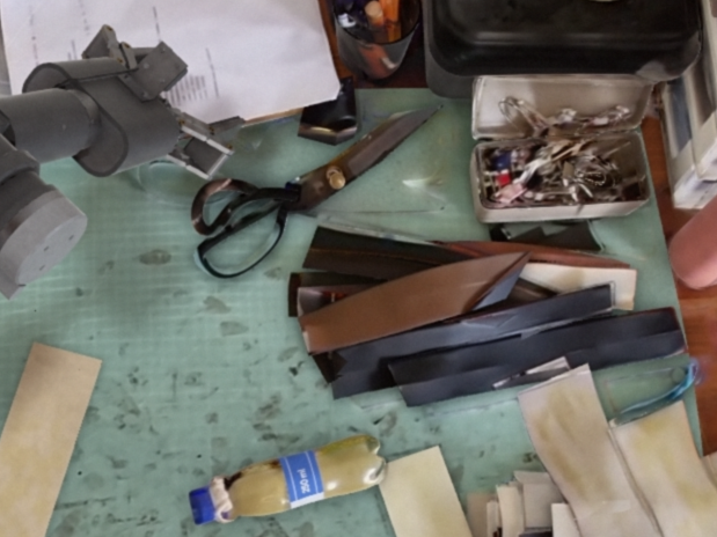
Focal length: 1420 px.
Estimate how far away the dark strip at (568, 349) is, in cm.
143.0
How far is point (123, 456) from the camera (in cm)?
128.8
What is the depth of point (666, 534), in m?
1.322
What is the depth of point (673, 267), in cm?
143.4
